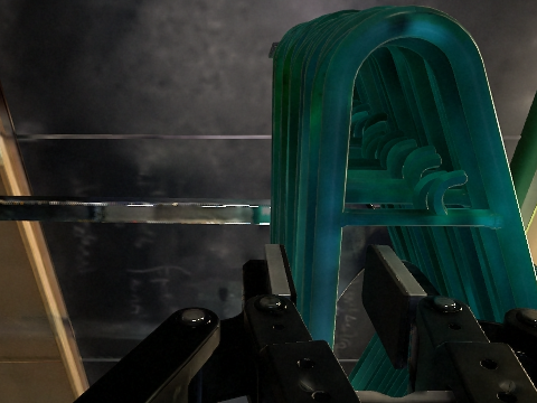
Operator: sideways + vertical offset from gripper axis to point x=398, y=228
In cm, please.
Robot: 8.6 centimeters right / 5.4 centimeters down
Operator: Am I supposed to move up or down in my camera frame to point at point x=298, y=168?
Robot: up
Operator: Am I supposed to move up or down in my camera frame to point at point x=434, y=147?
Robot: up
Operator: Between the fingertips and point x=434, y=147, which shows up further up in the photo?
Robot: point x=434, y=147
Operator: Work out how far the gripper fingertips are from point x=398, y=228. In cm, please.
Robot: ~20.4 centimeters
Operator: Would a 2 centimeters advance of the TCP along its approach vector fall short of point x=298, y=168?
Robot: yes
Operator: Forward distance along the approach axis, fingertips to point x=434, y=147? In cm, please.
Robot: ~2.7 centimeters
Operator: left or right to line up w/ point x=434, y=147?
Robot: right
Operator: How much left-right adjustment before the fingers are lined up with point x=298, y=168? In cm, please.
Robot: 0.2 centimeters left
